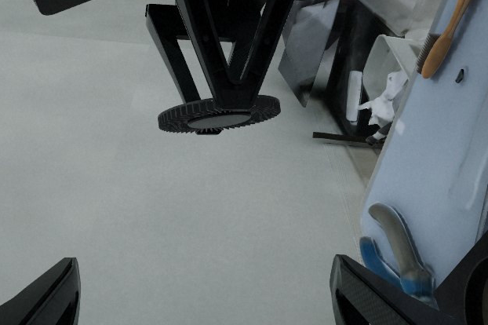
Q: Find: distance between gripper tips and the wooden-handled brush.
Options: 15.7 cm | 24.9 cm
A: 24.9 cm
Q: Vertical offset of the black round fan impeller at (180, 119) w.r.t. gripper axis, end-effector frame.
Options: 3.1 cm down | 3.1 cm up
A: 3.1 cm up
Q: Tell me the up/down offset of the surface at (242, 58) relative to the end effector's line of sight in the wrist image.
Options: 4.3 cm down | 4.3 cm up
A: 4.3 cm up
Q: Is the surface at (231, 4) inside 40 cm of the manipulator's finger tips?
Options: No | Yes
A: Yes
Q: Estimate the left/right move needed to align the gripper with the black round fan impeller. Use centimetres.
A: 1.0 cm to the left
